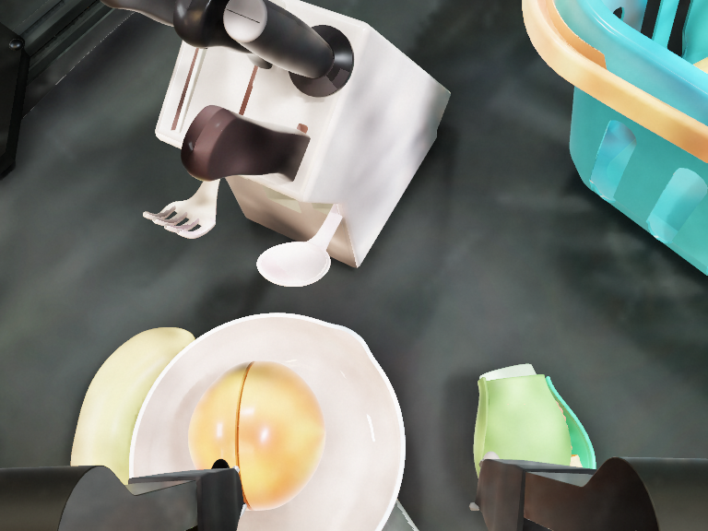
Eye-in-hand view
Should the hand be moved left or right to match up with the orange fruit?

left

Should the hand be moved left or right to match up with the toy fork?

left

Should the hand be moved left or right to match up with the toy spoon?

left

